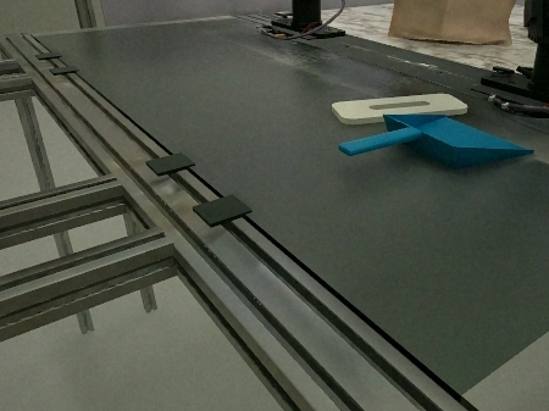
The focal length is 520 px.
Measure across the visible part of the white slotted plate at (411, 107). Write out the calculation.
True span ≈ 16.8 cm
Edges: (334, 114), (463, 103)
Span in pixels = √((463 − 334)² + (114 − 103)²) = 129 px
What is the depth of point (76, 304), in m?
0.34
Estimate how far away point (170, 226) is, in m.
0.40
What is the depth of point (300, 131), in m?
0.58
